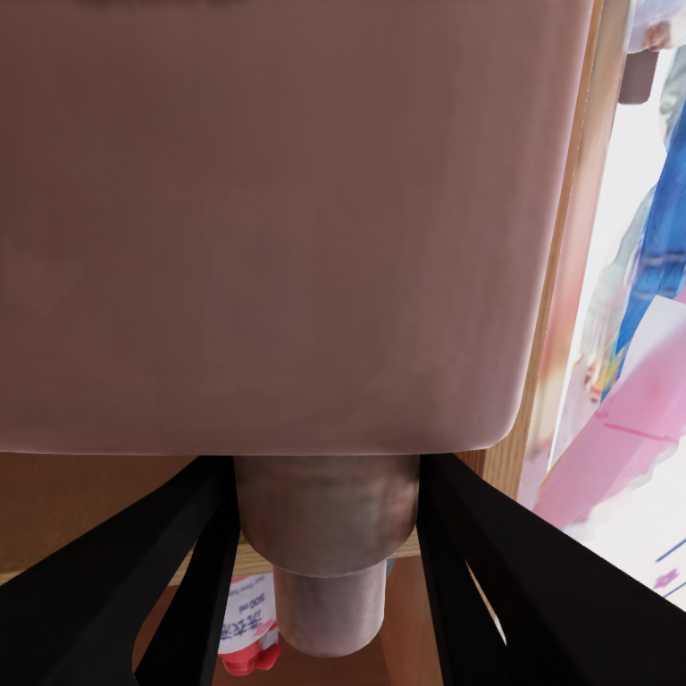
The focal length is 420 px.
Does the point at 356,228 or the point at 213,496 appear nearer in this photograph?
the point at 356,228

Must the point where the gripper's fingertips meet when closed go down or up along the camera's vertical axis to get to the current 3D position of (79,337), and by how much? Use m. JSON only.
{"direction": "up", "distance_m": 0.029}

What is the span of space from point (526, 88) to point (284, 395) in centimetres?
5.5

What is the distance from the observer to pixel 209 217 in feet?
0.20

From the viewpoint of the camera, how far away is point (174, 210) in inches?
2.44

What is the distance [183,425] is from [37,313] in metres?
0.03

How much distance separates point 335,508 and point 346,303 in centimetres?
4.5

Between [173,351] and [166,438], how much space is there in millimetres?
17

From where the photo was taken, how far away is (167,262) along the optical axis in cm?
6.4

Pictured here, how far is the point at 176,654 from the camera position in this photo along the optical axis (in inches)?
3.31

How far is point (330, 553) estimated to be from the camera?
90mm

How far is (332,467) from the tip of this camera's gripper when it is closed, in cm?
3.5

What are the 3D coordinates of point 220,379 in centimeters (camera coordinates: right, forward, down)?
(-2.0, 7.0, 0.6)

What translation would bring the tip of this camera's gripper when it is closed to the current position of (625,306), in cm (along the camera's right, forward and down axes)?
(23.6, 23.2, -5.7)

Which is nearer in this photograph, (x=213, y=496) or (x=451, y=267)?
(x=451, y=267)

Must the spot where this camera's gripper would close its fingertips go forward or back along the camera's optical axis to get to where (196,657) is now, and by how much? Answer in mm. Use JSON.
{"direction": "back", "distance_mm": 33}

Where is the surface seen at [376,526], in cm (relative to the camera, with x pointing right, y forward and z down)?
(0.7, 9.1, 3.9)

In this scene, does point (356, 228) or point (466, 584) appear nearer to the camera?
point (356, 228)

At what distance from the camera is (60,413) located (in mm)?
73

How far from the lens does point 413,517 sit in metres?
0.10

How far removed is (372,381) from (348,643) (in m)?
0.08

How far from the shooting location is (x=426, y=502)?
10.3cm

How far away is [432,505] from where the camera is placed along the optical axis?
0.338 feet

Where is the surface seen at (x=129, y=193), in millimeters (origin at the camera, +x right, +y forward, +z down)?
(-31, 62, -22)

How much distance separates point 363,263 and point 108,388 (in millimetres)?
47
